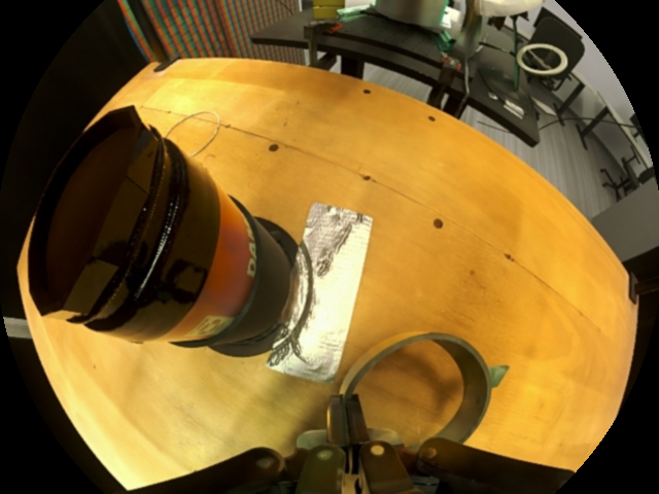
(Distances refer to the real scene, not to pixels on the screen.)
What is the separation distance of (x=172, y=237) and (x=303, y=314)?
0.116 m

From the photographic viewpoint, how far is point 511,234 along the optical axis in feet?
0.555

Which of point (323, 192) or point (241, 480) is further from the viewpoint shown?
point (323, 192)

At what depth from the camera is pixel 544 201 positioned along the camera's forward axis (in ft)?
0.596

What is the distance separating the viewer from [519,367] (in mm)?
132

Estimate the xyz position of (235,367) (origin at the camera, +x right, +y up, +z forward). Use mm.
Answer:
(-67, -86, 139)

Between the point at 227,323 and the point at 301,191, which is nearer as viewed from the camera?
the point at 227,323

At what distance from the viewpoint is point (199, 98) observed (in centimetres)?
22.9

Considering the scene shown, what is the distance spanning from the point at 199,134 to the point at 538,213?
0.383 m

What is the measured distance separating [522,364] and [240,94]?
0.415 m

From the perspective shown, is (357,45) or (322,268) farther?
(357,45)

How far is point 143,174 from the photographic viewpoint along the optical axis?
0.035 m

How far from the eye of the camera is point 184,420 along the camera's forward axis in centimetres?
12.3

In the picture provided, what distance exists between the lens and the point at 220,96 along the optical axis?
227 millimetres

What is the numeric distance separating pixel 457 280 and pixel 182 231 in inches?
6.93

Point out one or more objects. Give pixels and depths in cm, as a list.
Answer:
- dark holder (261, 314): 10.5 cm
- tape roll (472, 360): 9.7 cm

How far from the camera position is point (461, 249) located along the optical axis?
0.165m

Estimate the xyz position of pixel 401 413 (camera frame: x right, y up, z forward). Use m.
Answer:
(0.051, -0.119, 0.129)
